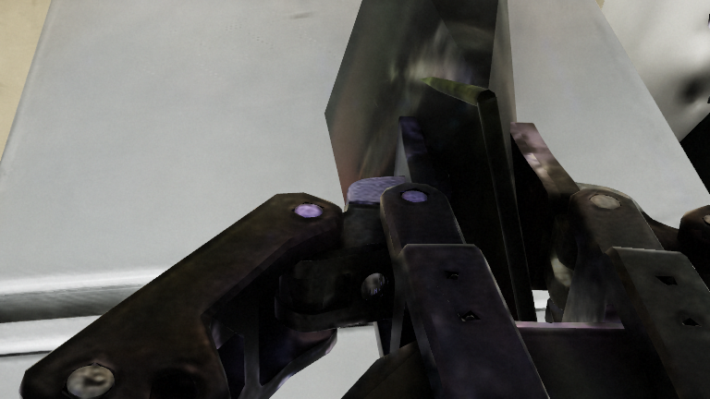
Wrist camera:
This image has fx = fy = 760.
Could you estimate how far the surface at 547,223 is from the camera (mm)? 140 mm
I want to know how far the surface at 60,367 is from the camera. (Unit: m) 0.087 m
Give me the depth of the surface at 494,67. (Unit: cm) 15.0 cm
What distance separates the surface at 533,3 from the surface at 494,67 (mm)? 405 mm
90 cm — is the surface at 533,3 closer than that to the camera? yes
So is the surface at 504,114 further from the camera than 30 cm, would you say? no
